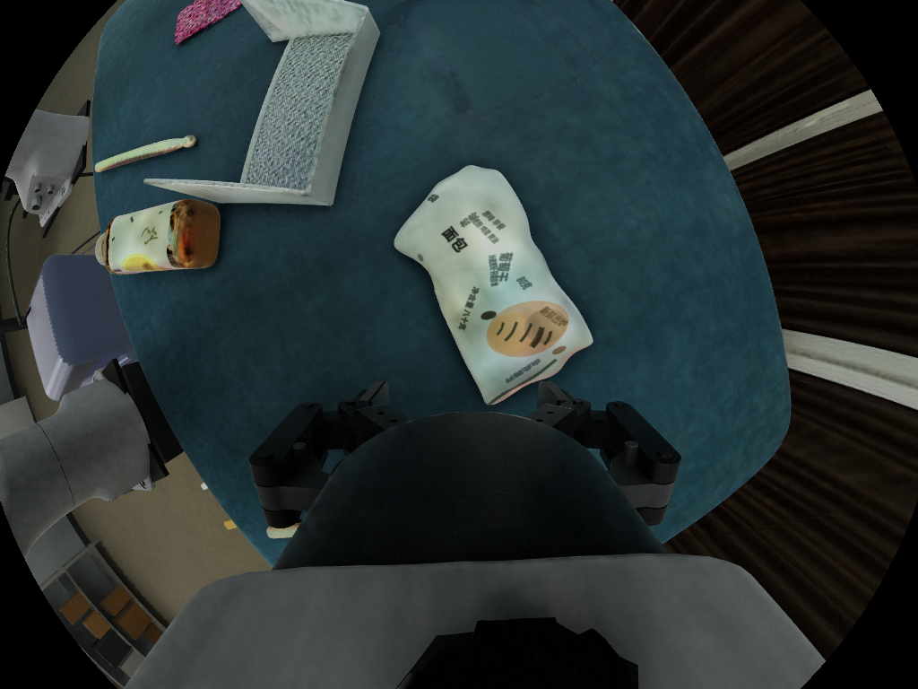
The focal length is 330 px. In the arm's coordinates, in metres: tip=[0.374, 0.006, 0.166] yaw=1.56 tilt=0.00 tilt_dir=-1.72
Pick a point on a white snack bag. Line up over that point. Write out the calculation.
White snack bag: at (470, 272)
Spot straight below the gripper: (462, 364)
Offset right in the image ≈ 0.005 m
Offset up in the image ≈ 0.073 m
Image right, in the arm's axes = (cos(yaw), sin(yaw)) = (cos(1.56), sin(1.56)) = (0.011, 1.000)
Image up, in the arm's axes = (-sin(yaw), cos(yaw)) = (-1.000, 0.011)
Move = offset right · image right + offset up · image up = 0.005 · (0.011, 1.000) + 0.073 · (-1.000, 0.011) = (-0.073, 0.006) m
Goal = tip + move = (0.374, 0.006) + (-0.073, 0.006) = (0.301, 0.012) m
Distance to move = √((-0.073)² + 0.006²) = 0.073 m
Lined up to begin with (within 0.02 m)? 0.073 ≥ 0.02, so no
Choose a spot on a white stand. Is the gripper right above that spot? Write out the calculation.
White stand: at (315, 56)
Spot straight below the gripper: (462, 364)
Offset right in the image ≈ -0.144 m
Offset up in the image ≈ 0.304 m
Image right, in the arm's axes = (cos(yaw), sin(yaw)) = (cos(1.56), sin(1.56)) = (0.011, 1.000)
Image up, in the arm's axes = (-sin(yaw), cos(yaw)) = (-1.000, 0.011)
Move = offset right · image right + offset up · image up = -0.144 · (0.011, 1.000) + 0.304 · (-1.000, 0.011) = (-0.306, -0.141) m
Goal = tip + move = (0.374, 0.006) + (-0.306, -0.141) = (0.068, -0.135) m
Distance to move = √((-0.306)² + (-0.141)²) = 0.337 m
Lined up (within 0.02 m)? 0.337 ≥ 0.02, so no
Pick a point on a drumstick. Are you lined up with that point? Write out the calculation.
Drumstick: at (173, 146)
Spot straight below the gripper: (462, 364)
Offset right in the image ≈ -0.312 m
Offset up in the image ≈ 0.236 m
Image right, in the arm's axes = (cos(yaw), sin(yaw)) = (cos(1.56), sin(1.56)) = (0.011, 1.000)
Image up, in the arm's axes = (-sin(yaw), cos(yaw)) = (-1.000, 0.011)
Move = offset right · image right + offset up · image up = -0.312 · (0.011, 1.000) + 0.236 · (-1.000, 0.011) = (-0.239, -0.309) m
Goal = tip + move = (0.374, 0.006) + (-0.239, -0.309) = (0.135, -0.303) m
Distance to move = √((-0.239)² + (-0.309)²) = 0.391 m
Lined up (within 0.02 m)? 0.391 ≥ 0.02, so no
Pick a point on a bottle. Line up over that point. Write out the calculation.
Bottle: at (175, 242)
Spot straight below the gripper: (462, 364)
Offset right in the image ≈ -0.234 m
Offset up in the image ≈ 0.111 m
Image right, in the arm's axes = (cos(yaw), sin(yaw)) = (cos(1.56), sin(1.56)) = (0.011, 1.000)
Image up, in the arm's axes = (-sin(yaw), cos(yaw)) = (-1.000, 0.011)
Move = offset right · image right + offset up · image up = -0.234 · (0.011, 1.000) + 0.111 · (-1.000, 0.011) = (-0.114, -0.233) m
Goal = tip + move = (0.374, 0.006) + (-0.114, -0.233) = (0.260, -0.227) m
Distance to move = √((-0.114)² + (-0.233)²) = 0.259 m
Lined up to begin with (within 0.02 m)? 0.259 ≥ 0.02, so no
